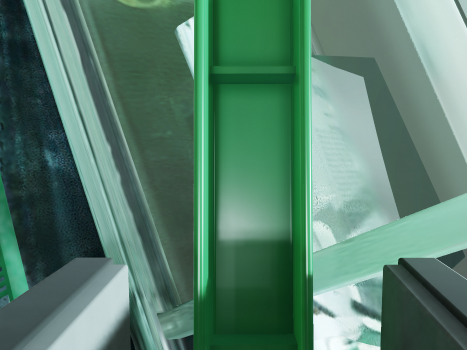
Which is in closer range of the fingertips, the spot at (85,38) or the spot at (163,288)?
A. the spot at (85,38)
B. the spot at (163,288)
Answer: B.
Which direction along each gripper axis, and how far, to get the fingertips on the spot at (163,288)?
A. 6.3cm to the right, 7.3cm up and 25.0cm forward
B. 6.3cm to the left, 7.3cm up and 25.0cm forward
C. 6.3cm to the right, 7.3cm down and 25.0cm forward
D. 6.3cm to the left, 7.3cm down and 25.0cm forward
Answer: D.
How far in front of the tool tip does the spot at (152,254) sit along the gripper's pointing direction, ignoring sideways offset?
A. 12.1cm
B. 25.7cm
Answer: B.
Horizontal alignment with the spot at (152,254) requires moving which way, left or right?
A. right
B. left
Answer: B.
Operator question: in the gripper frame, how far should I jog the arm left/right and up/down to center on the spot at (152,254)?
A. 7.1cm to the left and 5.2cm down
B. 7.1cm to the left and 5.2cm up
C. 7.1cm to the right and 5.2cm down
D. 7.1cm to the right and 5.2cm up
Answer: A.
